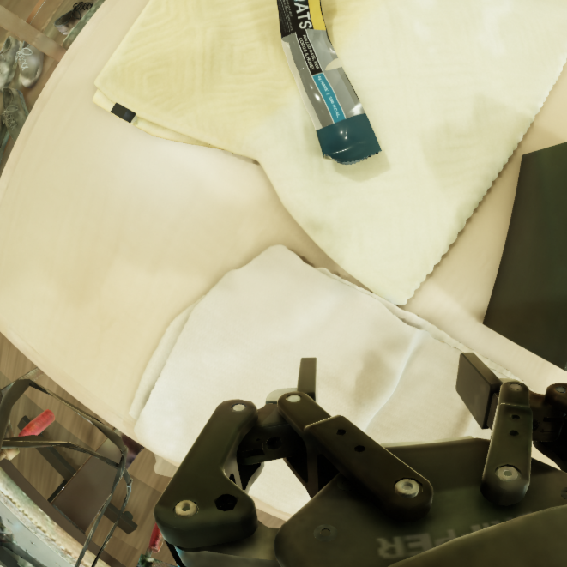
[INFO] wrist cam up-down from the tool axis to the black box at (560, 247): 2.4 in up
[INFO] EE vertical move in image to aim at the snack bar wrapper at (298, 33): Up
[INFO] left-right and up-down from the tool axis to the point at (388, 218): 0.6 in right; 2.8 in up
[INFO] camera-to-snack bar wrapper distance: 7.2 in
[INFO] fingertip-to-point at (154, 369) distance: 7.7 in
[INFO] the black box at (560, 247) side relative to gripper (left/right): Right
[INFO] sensor-to-black box at (560, 247) distance: 7.4 in
